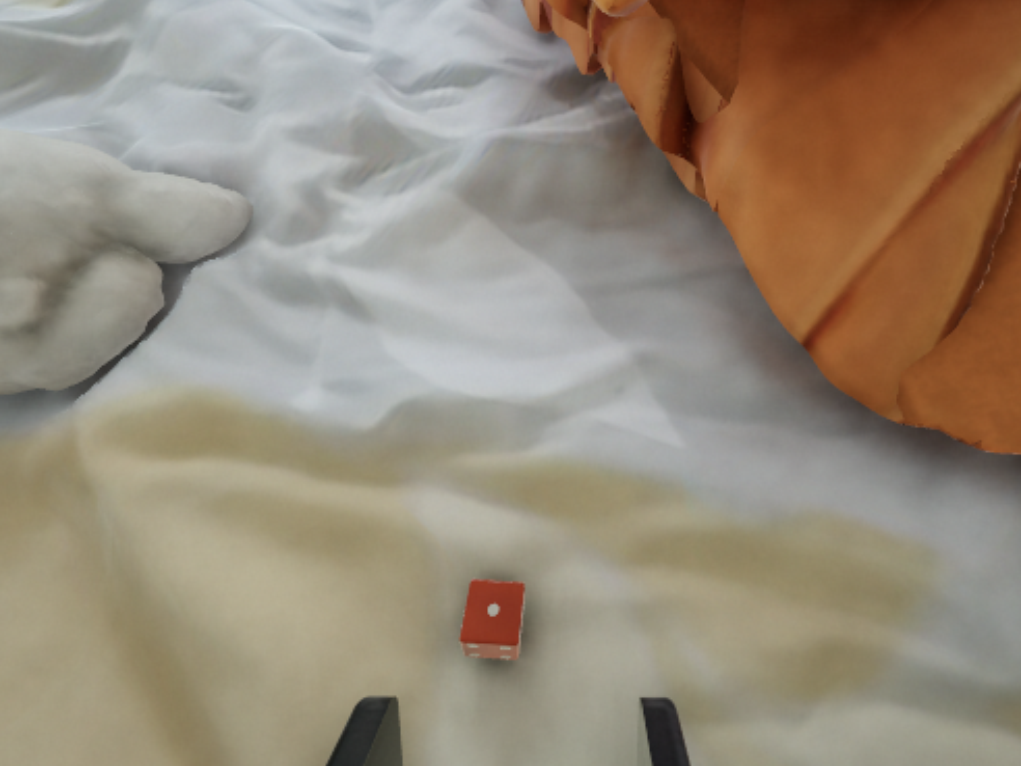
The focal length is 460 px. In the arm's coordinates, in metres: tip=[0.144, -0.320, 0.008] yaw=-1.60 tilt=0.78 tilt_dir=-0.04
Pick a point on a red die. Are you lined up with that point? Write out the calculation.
Red die: at (494, 625)
Going straight down, the gripper lands at: (531, 709)
Gap right in the image ≈ -0.010 m
Gap up in the image ≈ 0.018 m
Image right, in the arm's axes = (cos(yaw), sin(yaw)) = (cos(-1.60), sin(-1.60)) = (-0.029, -1.000)
Image up, in the arm's axes = (-sin(yaw), cos(yaw)) = (1.000, -0.029)
Move = gap right × image right + gap up × image up = -0.010 × (-0.029, -1.000) + 0.018 × (1.000, -0.029) = (0.018, 0.009) m
New position = tip + move = (0.144, -0.320) + (0.018, 0.009) = (0.162, -0.311) m
Length of the move = √(0.018² + 0.009²) = 0.02012 m
Lined up (within 0.02 m)? 0.02012 ≥ 0.02, so no
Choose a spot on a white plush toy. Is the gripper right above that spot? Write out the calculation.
White plush toy: at (54, 227)
Going straight down, the gripper lands at: (531, 709)
Gap right in the image ≈ -0.184 m
Gap up in the image ≈ 0.142 m
Image right, in the arm's axes = (cos(yaw), sin(yaw)) = (cos(-1.60), sin(-1.60)) = (-0.029, -1.000)
Image up, in the arm's axes = (-sin(yaw), cos(yaw)) = (1.000, -0.029)
Move = gap right × image right + gap up × image up = -0.184 × (-0.029, -1.000) + 0.142 × (1.000, -0.029) = (0.147, 0.180) m
New position = tip + move = (0.144, -0.320) + (0.147, 0.180) = (0.291, -0.140) m
Length of the move = √(0.147² + 0.180²) = 0.232 m
Lined up (within 0.02 m)? 0.232 ≥ 0.02, so no
